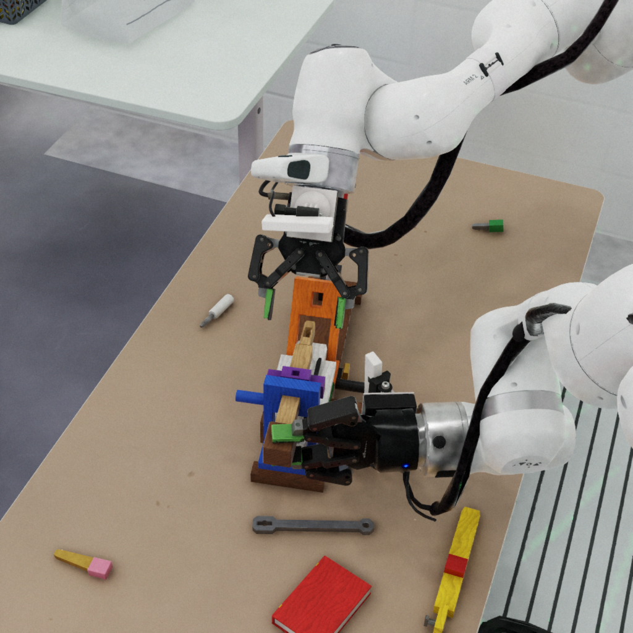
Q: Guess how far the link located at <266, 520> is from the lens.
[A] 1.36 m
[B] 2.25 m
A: [A]
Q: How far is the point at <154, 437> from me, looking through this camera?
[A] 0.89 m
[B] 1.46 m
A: [B]
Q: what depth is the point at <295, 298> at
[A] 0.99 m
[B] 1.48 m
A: [B]
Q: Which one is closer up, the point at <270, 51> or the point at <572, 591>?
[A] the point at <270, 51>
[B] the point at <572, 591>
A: [B]
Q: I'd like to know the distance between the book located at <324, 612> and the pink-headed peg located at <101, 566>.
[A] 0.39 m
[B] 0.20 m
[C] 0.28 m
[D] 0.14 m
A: [C]
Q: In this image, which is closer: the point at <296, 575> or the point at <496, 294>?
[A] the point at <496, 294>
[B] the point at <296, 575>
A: [B]
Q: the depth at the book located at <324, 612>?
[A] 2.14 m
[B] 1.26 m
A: [B]
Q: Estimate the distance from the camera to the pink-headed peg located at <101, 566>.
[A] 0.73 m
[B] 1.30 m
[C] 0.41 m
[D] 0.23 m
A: [B]
